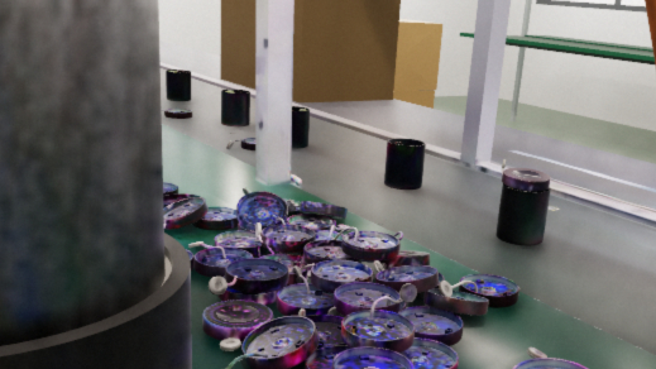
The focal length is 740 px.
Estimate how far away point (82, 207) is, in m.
0.232
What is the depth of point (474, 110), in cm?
133.4
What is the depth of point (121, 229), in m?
0.249
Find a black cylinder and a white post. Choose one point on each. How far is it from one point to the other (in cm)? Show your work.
Black cylinder: at (410, 177), depth: about 117.0 cm
White post: at (277, 134), depth: about 109.7 cm
Difference across the image: about 20.9 cm
Depth difference = 117.0 - 109.7 = 7.3 cm
Total distance = sqrt(difference across the image^2 + depth difference^2) = sqrt(20.9^2 + 7.3^2) = 22.1 cm
